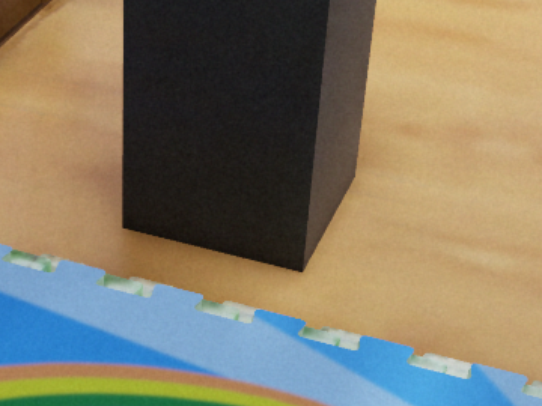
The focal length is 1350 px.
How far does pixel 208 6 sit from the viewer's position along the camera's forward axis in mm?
883

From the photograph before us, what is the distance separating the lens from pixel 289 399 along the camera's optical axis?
0.75 meters

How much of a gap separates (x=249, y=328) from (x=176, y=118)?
0.20 m

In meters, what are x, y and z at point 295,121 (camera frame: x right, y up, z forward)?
(0.016, 0.054, 0.906)

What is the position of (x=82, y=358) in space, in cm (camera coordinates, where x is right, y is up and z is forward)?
(-10.8, -8.9, 76.6)

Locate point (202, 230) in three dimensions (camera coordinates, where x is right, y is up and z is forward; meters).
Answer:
(-0.050, -0.020, 0.978)

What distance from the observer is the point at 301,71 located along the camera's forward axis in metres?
0.89

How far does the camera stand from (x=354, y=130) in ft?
3.39

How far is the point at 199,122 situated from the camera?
0.93 metres

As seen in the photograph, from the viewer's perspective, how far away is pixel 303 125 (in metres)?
0.91

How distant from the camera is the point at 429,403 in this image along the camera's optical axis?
0.76 meters

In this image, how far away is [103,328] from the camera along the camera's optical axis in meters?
0.79

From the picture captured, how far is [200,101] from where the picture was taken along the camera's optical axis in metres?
0.92
